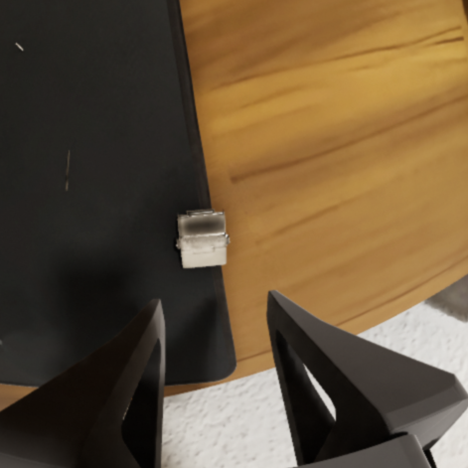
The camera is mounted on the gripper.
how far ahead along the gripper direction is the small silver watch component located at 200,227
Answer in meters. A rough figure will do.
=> 0.04 m
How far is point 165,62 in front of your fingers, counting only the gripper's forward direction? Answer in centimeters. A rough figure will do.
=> 5 cm
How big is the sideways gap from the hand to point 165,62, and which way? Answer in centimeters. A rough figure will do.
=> left 2 cm
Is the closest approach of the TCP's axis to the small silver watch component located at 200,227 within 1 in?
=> yes
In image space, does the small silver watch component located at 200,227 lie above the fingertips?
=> yes
